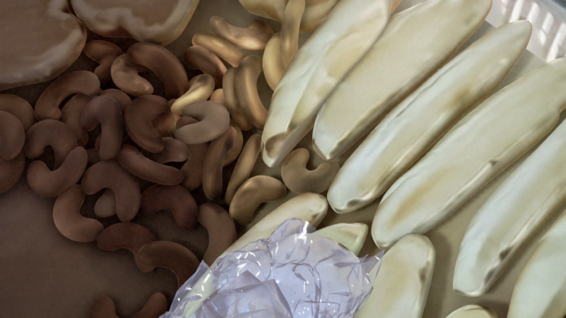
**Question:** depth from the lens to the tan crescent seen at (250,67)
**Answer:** 108.3 cm

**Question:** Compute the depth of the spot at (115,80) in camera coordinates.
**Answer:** 109.6 cm

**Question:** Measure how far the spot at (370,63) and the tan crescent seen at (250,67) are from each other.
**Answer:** 15.5 cm

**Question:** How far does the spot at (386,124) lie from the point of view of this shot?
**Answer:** 102.4 cm

